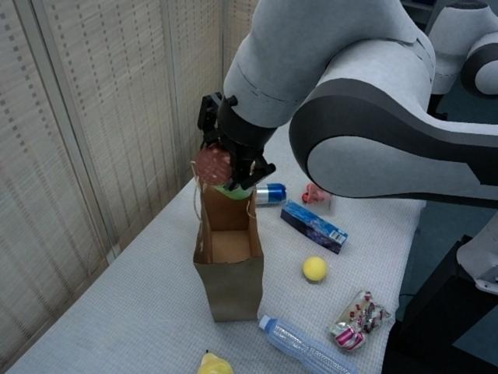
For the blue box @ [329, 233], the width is 7.0 cm.
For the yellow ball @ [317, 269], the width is 6.2 cm.
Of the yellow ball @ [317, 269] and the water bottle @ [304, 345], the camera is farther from the yellow ball.
